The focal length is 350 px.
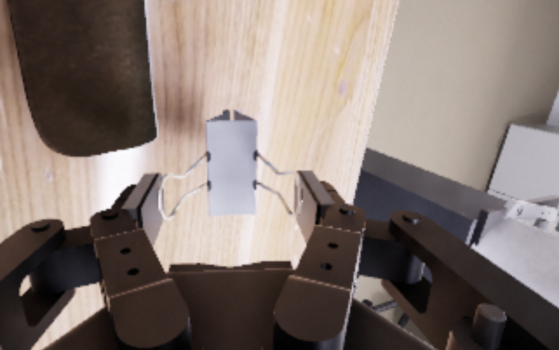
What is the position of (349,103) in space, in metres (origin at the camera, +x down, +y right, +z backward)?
(-0.060, 0.056, -0.299)

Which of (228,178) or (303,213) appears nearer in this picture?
(303,213)

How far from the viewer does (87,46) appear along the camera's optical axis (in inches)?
6.15

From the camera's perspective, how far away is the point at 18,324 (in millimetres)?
81

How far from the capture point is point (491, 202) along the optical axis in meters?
0.57

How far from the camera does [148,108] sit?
7.18 inches

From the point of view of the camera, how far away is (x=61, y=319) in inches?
8.92

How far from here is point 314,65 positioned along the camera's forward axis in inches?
10.47

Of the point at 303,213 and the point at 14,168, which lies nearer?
the point at 303,213

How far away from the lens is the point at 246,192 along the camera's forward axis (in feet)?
0.59

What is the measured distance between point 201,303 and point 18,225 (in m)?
0.18

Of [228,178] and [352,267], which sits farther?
[228,178]

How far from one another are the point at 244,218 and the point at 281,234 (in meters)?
0.04

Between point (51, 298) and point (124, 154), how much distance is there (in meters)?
0.13

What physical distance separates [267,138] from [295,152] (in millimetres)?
31

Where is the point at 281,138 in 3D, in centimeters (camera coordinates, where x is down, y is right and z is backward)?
(-2.9, -0.1, -27.3)

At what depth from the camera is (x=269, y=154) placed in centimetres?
27.2
